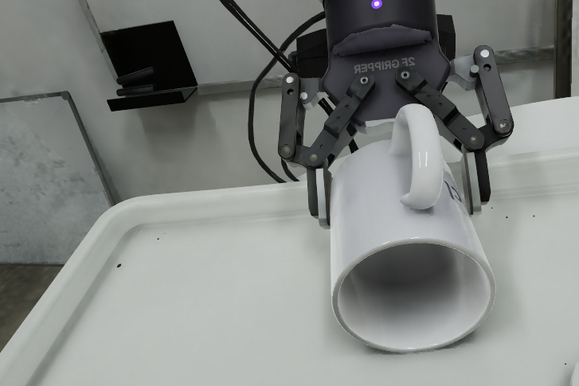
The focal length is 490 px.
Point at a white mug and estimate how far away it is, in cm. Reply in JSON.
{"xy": [411, 232], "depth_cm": 22.9}
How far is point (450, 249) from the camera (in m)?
0.30
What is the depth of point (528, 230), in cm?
33.0
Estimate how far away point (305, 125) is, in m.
1.20
